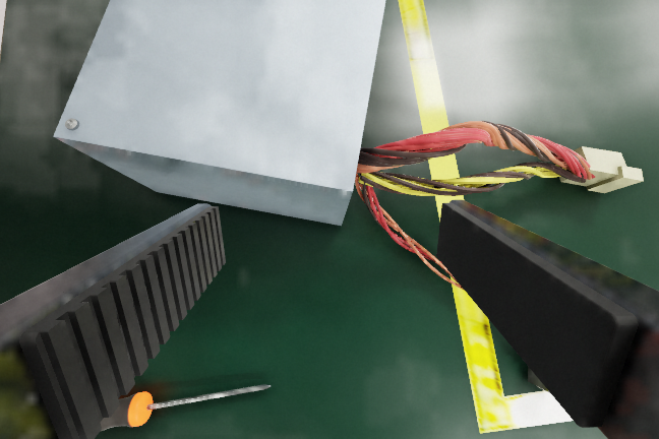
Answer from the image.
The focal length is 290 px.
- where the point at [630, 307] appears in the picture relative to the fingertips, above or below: Below.
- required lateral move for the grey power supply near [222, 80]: Left.
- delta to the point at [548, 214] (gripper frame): Right by 17 centimeters / down by 3 centimeters / forward by 11 centimeters.
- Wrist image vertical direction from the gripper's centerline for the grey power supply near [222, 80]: Up.
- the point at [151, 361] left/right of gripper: Left.
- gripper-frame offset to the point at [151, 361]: Left by 12 centimeters / down by 11 centimeters / forward by 5 centimeters.
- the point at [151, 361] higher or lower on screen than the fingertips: Lower.
